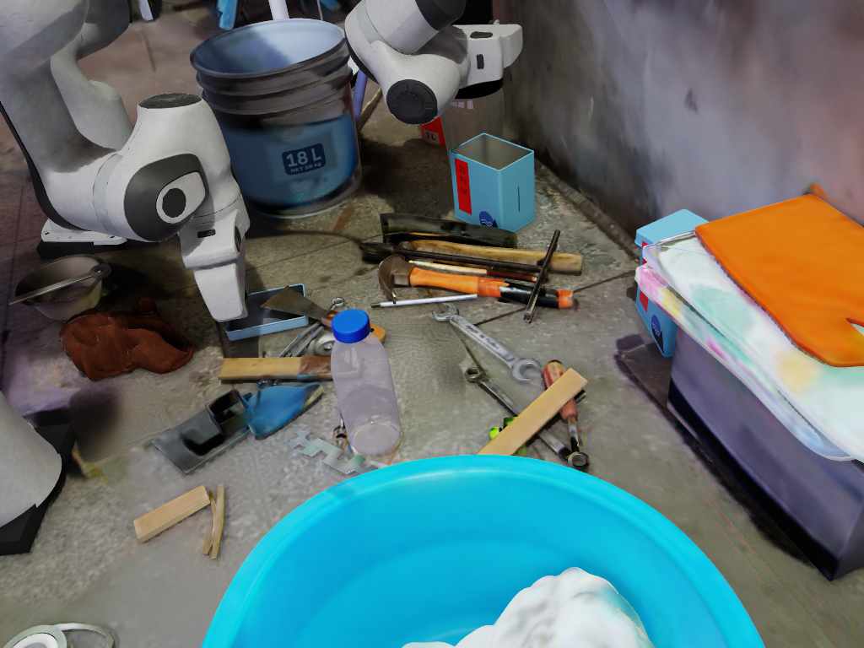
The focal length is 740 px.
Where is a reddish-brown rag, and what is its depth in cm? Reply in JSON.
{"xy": [84, 341], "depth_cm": 102.9}
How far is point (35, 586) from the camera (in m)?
0.775
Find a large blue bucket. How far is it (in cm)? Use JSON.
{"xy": [305, 154], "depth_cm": 124.5}
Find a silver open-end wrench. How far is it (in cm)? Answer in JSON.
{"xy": [514, 359], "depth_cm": 95.8}
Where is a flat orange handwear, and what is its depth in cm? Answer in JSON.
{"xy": [791, 277], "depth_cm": 66.9}
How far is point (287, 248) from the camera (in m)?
1.238
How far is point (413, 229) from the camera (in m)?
1.162
